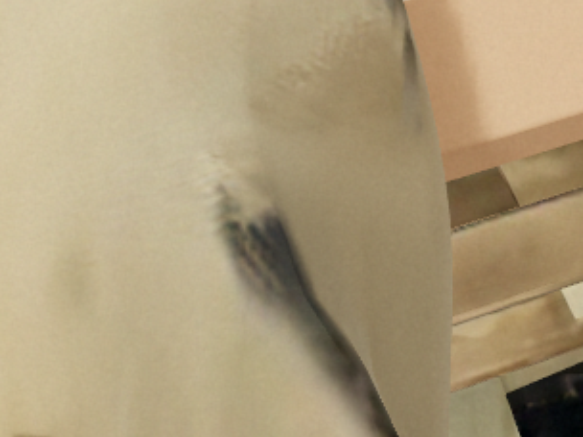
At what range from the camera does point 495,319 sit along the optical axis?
0.728 m

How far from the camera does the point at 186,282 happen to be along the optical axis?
0.110 m

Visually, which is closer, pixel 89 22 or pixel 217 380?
pixel 217 380

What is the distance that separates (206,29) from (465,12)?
94mm

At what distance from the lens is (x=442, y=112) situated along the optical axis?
0.735 ft

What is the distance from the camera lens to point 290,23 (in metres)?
0.160

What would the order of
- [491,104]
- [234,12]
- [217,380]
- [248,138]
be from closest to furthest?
[217,380] < [248,138] < [234,12] < [491,104]

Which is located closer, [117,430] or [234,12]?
[117,430]

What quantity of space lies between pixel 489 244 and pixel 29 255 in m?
0.353

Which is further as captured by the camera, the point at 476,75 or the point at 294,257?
the point at 476,75

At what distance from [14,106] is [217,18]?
0.107 ft

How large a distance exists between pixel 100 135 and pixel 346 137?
0.112ft

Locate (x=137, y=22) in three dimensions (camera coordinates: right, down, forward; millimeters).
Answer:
(-23, -29, 155)

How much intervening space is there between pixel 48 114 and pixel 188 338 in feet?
0.194

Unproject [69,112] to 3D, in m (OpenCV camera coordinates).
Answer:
(-0.031, -0.015, 0.150)

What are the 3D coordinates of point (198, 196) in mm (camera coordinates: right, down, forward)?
(-10, -2, 118)

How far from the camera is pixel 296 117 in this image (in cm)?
14.6

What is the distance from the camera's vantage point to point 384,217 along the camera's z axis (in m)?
0.147

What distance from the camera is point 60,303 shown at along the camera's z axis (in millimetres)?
130

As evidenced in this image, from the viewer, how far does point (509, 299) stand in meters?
0.467

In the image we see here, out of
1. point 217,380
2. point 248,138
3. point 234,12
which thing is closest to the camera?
point 217,380

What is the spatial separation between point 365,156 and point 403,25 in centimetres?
3.7

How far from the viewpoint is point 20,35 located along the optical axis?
162mm
